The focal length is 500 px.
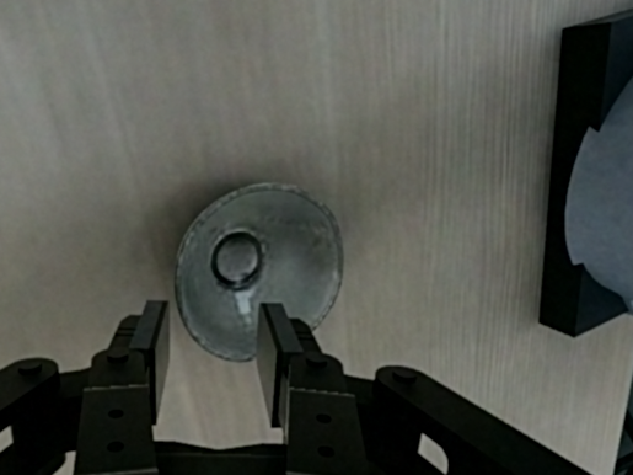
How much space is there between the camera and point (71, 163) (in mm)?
175

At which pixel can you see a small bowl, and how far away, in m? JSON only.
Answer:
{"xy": [258, 255], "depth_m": 0.221}

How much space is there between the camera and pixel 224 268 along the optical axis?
0.212 m

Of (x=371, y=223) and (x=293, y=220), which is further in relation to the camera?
(x=371, y=223)

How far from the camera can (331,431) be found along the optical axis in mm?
81

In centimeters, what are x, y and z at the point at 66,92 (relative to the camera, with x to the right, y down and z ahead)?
(-9.1, -5.2, 17.0)

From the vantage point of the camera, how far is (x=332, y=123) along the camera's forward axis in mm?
235

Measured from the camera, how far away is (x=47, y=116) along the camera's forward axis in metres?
0.167

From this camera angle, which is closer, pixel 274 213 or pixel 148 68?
pixel 148 68

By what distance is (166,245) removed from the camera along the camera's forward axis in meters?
0.204

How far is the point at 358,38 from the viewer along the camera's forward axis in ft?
0.762

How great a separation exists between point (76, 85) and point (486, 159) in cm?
20.9

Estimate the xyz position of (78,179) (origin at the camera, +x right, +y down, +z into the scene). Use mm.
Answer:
(-92, -22, 178)

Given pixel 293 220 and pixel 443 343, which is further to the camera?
pixel 443 343

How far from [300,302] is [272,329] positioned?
8.8 cm

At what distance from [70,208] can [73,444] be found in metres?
0.107

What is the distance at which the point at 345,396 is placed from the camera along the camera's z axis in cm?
9.3

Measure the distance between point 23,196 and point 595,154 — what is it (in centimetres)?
27.1
